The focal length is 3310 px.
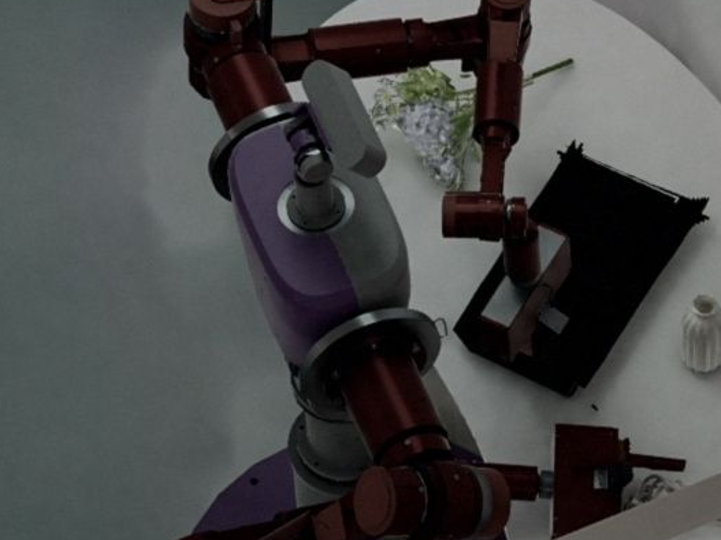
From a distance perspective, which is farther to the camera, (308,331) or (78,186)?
(78,186)

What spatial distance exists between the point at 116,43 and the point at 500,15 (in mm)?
1582

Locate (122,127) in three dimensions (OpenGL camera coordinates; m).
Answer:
(-0.404, 0.241, -5.615)

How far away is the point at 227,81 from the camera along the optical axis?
413.8cm

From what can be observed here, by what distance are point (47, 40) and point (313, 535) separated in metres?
2.044

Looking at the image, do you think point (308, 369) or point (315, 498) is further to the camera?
point (315, 498)

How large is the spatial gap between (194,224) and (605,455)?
1418mm

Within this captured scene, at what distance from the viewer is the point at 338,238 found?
3910 millimetres

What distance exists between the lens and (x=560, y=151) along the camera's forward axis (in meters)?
4.548

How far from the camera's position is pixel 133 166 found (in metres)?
5.568

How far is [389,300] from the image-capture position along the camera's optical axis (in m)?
3.898

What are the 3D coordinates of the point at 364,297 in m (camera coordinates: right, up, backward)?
(0.005, -0.032, -3.875)

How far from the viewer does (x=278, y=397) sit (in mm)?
5290

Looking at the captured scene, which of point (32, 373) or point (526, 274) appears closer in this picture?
point (526, 274)

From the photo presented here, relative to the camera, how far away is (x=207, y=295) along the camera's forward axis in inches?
212.96

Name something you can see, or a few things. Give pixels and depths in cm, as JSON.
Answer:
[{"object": "white ribbed vase", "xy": [697, 342], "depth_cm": 431.8}]

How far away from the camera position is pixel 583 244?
14.474 feet

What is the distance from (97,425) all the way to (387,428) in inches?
59.80
